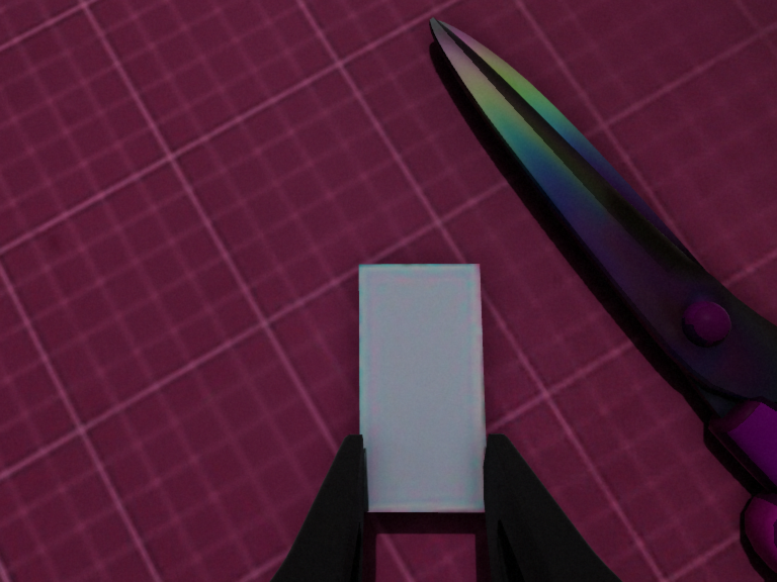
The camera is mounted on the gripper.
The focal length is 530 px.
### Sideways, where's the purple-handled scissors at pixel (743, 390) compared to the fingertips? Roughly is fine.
Right: 3 inches.

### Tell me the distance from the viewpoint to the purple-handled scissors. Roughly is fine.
5 inches.

